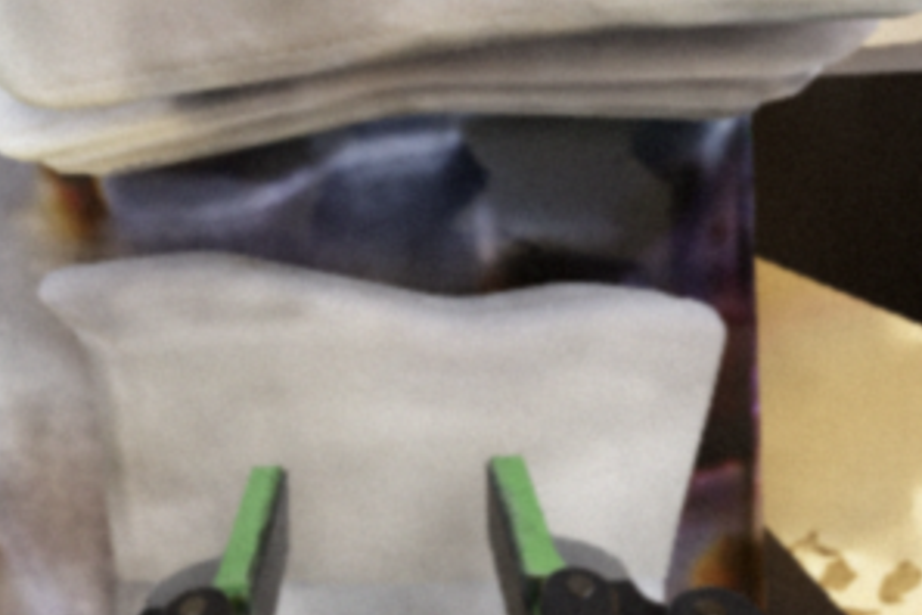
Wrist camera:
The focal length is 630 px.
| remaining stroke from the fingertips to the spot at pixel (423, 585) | 0.02m |
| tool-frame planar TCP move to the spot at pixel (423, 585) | 0.01m to the right and 0.05m down |
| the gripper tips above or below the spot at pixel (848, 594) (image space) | above |
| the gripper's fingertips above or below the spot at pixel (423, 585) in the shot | above |
